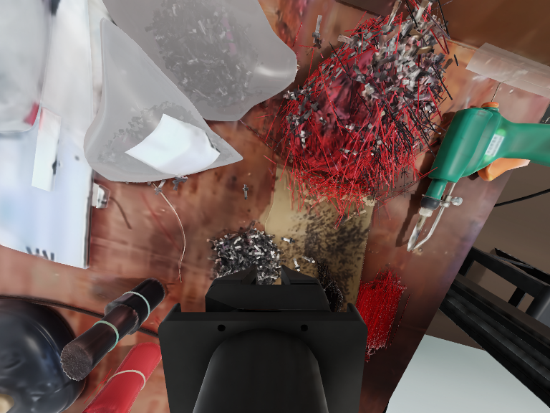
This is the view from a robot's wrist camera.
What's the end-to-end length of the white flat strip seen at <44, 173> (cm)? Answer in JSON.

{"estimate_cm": 9.9}

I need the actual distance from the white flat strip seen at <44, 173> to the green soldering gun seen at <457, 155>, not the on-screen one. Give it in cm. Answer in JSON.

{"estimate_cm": 50.6}

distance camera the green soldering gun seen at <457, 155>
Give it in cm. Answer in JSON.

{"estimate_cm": 23.1}

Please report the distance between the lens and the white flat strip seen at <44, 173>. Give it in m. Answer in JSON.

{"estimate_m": 0.251}

